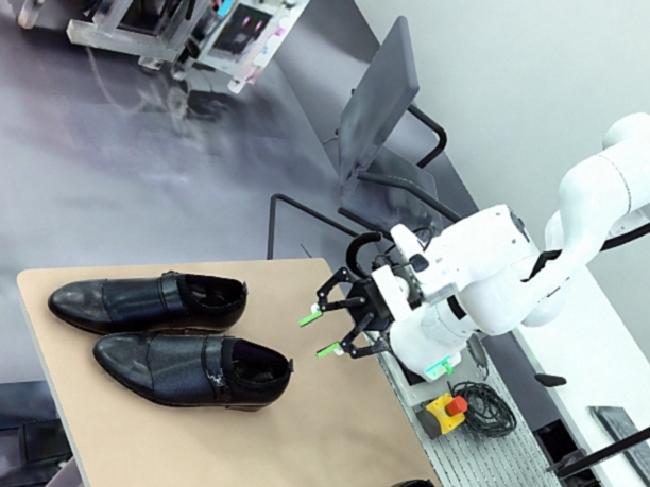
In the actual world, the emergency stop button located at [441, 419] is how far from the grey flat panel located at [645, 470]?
0.70 metres.
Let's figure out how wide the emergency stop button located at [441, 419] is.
0.07 metres.
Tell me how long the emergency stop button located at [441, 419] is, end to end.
0.11 metres.
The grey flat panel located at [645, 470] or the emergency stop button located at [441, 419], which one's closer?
The emergency stop button.
